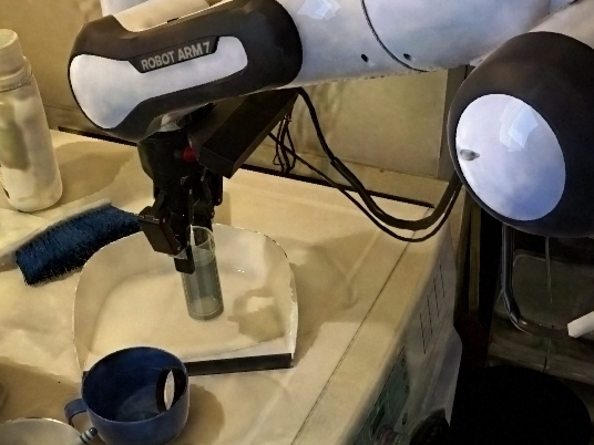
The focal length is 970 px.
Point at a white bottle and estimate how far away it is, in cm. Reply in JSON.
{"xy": [33, 175], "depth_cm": 124.4}
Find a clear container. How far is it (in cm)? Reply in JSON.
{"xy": [194, 285], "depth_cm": 105.3}
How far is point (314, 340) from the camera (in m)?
1.058
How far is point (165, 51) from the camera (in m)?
0.684
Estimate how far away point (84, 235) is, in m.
1.182
